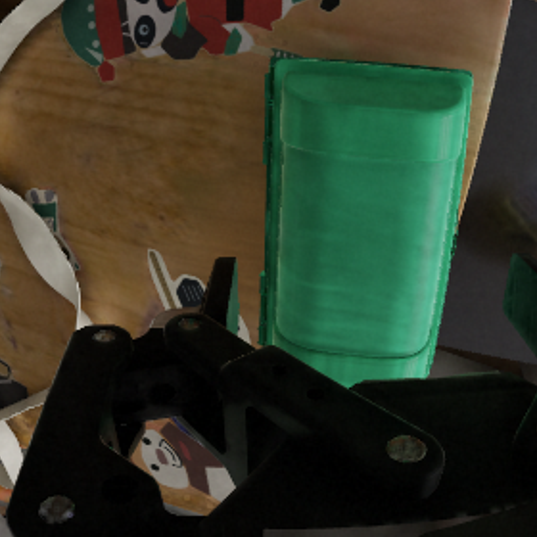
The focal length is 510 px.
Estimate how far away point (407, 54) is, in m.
0.247
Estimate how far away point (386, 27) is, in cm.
24.5
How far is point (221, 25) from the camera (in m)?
0.259
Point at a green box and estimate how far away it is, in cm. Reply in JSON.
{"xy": [346, 200], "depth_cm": 17.3}
